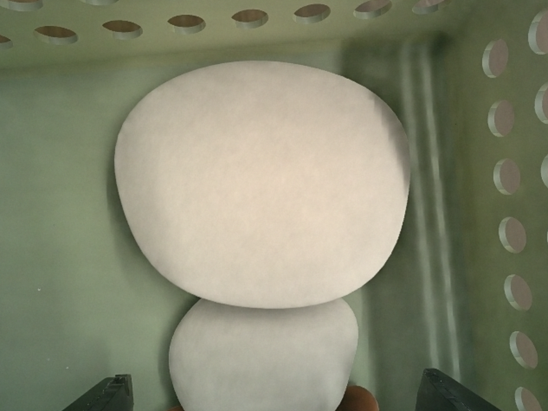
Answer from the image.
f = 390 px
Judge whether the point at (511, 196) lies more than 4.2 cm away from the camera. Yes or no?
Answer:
yes
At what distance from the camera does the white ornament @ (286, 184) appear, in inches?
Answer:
3.7
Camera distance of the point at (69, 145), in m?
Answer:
0.111
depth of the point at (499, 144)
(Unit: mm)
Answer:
99
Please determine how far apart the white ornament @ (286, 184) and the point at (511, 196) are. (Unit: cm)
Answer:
5.6
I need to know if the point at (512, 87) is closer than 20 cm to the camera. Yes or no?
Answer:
yes
